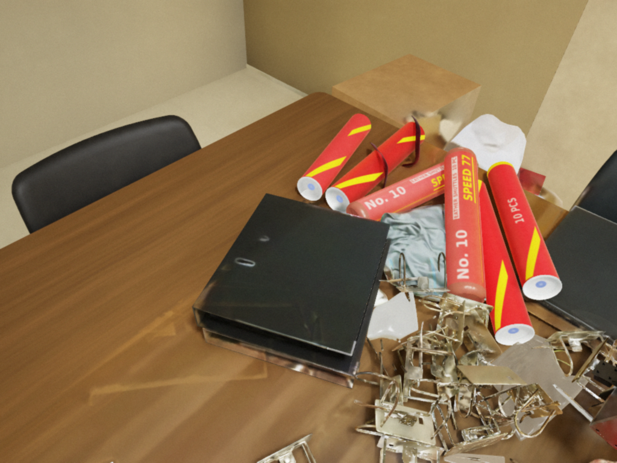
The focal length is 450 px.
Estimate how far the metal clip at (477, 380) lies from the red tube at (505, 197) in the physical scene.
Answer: 52.0 centimeters
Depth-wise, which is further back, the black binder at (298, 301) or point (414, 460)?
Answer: the black binder at (298, 301)
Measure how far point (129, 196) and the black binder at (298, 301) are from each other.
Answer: 58.5 centimeters
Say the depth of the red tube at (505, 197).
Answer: 106.0 centimeters
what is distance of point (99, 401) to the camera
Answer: 75.7 centimeters
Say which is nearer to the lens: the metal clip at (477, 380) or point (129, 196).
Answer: the metal clip at (477, 380)
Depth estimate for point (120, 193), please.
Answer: 112.6 centimeters
